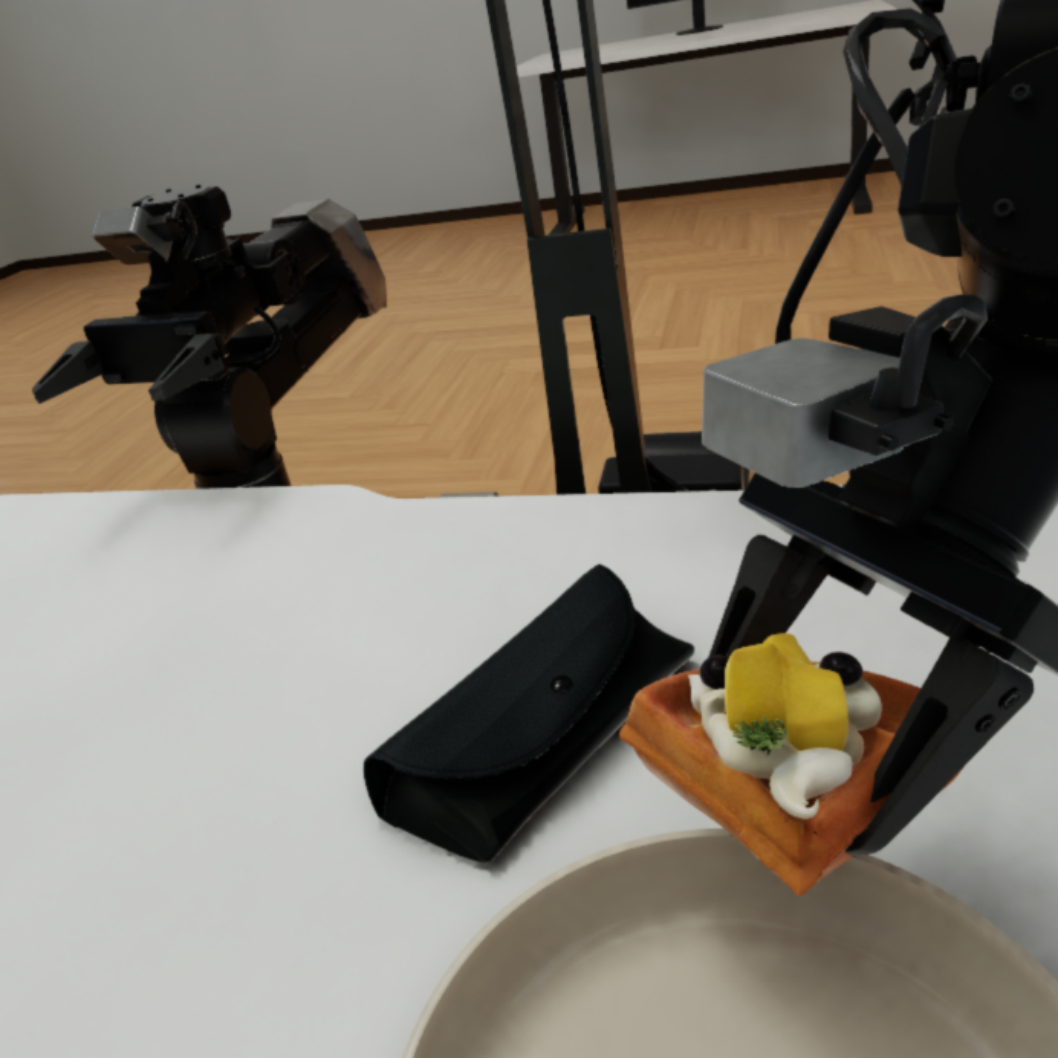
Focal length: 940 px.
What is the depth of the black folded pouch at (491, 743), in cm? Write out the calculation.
Physical size ≈ 15.6 cm
Edges: (407, 831), (632, 600)
Size in pixels = √((632 − 407)² + (831 − 600)²) = 322 px
Depth = focal length × physical size ÷ size in pixels = 940 × 15.6 ÷ 322 = 45.5 cm
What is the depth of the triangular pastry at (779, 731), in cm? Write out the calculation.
Physical size ≈ 6.9 cm
Edges: (709, 817), (845, 652)
Size in pixels = √((845 − 709)² + (817 − 652)²) = 214 px
Depth = focal length × physical size ÷ size in pixels = 940 × 6.9 ÷ 214 = 30.3 cm
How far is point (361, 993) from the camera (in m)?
0.355
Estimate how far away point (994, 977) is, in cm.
29.9
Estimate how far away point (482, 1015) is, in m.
0.323
